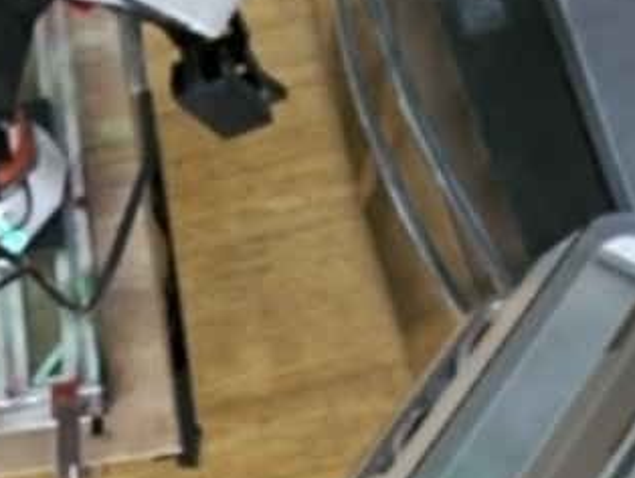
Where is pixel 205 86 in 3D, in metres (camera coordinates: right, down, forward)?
(-0.050, -0.068, 0.445)

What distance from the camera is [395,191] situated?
4.339 ft

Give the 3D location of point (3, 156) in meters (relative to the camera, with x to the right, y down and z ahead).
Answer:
(-0.131, -0.034, 0.411)

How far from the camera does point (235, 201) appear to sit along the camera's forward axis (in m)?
1.880

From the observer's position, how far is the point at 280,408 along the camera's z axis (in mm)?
1808

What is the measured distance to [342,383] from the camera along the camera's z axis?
1.823 meters

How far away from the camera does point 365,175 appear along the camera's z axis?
5.799ft

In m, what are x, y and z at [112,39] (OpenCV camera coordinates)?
(-0.243, -0.235, 1.167)

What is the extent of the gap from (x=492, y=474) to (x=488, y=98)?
516 millimetres

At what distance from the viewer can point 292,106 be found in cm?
192.5

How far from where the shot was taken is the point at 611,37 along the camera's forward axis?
1.021 meters

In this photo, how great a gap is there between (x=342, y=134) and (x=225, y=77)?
1.481 m

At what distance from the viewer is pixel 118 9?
427 mm

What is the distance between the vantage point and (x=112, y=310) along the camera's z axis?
1.101 m
